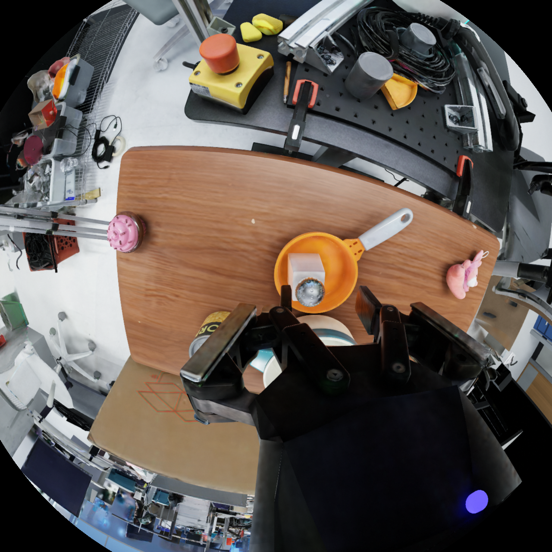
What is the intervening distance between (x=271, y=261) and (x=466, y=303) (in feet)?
1.092

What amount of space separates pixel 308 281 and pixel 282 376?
108 mm

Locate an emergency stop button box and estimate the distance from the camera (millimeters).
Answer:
[222,76], 169 millimeters

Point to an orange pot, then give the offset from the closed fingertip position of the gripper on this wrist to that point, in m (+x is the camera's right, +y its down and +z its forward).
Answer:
(338, 255), offset (0.034, -0.039, 0.074)

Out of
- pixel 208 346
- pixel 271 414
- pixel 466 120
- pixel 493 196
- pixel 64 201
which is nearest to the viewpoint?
pixel 271 414

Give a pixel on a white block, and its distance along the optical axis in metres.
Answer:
(308, 294), 0.176 metres

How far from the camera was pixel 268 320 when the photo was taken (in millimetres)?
122

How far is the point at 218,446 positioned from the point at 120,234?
0.320 meters

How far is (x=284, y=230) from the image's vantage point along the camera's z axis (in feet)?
0.793

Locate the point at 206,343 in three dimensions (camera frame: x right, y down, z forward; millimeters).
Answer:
(-29, 28, 87)

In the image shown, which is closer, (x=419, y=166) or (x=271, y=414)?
(x=271, y=414)

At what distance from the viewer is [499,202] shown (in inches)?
9.91

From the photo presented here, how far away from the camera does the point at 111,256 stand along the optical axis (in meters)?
1.031

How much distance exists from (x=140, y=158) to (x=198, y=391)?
10.66 inches

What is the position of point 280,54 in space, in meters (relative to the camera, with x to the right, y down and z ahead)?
(0.006, -0.309, 0.198)

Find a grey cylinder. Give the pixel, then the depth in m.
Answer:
(369, 63), 0.146 m

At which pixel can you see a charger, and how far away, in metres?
[107,152], 0.794 metres

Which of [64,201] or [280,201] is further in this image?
[64,201]

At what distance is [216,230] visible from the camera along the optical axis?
0.242 meters

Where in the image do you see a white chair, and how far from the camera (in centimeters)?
(53,379), 85.4 centimeters

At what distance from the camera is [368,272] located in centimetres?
25.7

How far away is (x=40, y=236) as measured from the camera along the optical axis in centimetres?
71.6

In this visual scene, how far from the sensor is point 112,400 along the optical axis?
0.263 meters
